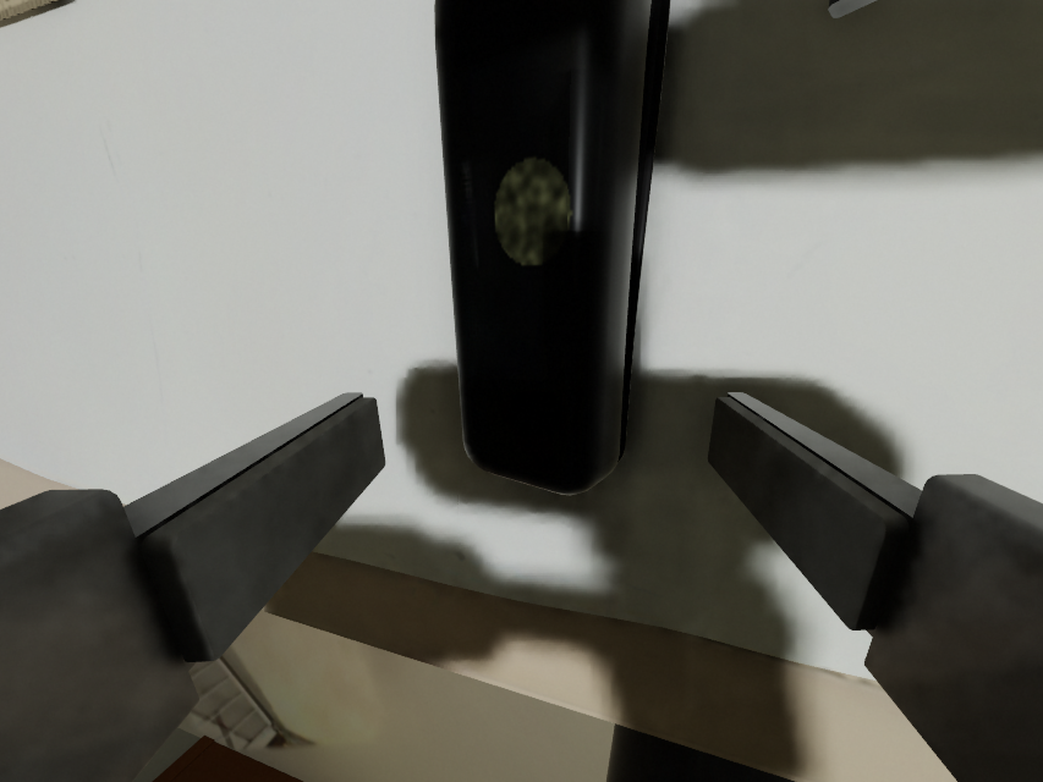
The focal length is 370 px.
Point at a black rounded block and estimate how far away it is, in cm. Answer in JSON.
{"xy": [538, 219], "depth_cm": 8.7}
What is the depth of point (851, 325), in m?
0.113
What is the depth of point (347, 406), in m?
0.078
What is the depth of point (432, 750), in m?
1.429
